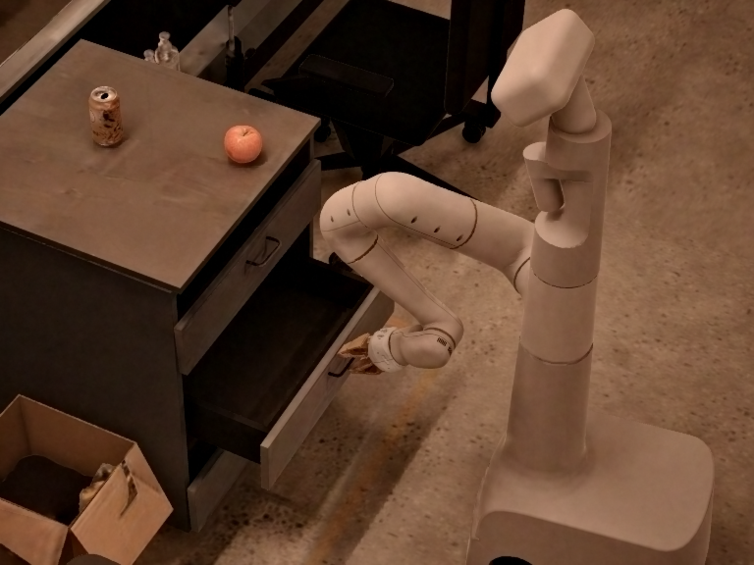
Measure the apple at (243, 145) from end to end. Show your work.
Real size ≈ 7.9 cm
Edges: (243, 125), (243, 162)
Size in pixels = 162 - 125 = 37 px
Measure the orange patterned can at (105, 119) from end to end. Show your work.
Real size ≈ 12.6 cm
Edges: (102, 86), (108, 145)
Size in pixels = √((108 - 102)² + (145 - 86)²) = 59 px
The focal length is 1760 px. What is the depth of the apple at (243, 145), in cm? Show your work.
Depth = focal length · real size / size in pixels = 1760 · 7.9 / 37 = 375.8 cm
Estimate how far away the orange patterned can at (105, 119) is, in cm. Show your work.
Depth = focal length · real size / size in pixels = 1760 · 12.6 / 59 = 375.9 cm
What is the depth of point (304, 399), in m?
3.80
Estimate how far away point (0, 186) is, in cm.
368.4
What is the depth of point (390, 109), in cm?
451.1
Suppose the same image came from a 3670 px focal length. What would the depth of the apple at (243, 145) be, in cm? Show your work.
Depth = focal length · real size / size in pixels = 3670 · 7.9 / 37 = 783.6 cm
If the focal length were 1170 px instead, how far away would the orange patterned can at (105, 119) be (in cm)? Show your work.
Depth = focal length · real size / size in pixels = 1170 · 12.6 / 59 = 249.9 cm
